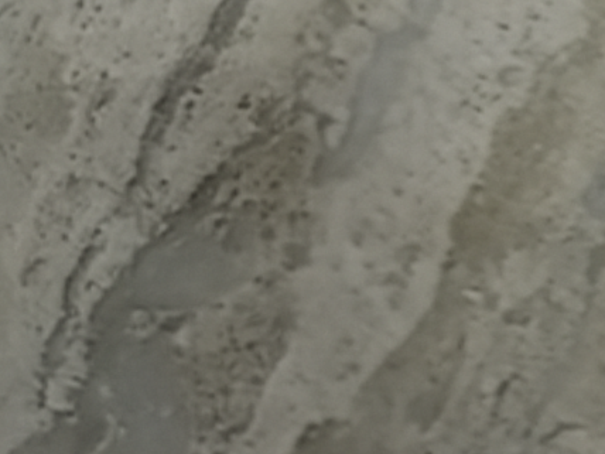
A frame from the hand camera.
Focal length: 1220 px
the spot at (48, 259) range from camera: 21 centimetres.
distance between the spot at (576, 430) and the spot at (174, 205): 7 centimetres.
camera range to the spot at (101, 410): 20 centimetres.
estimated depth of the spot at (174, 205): 21 centimetres.
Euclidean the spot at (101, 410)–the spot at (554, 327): 7 centimetres.
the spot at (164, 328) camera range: 20 centimetres.
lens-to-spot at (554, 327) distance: 19 centimetres.
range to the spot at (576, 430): 19 centimetres.
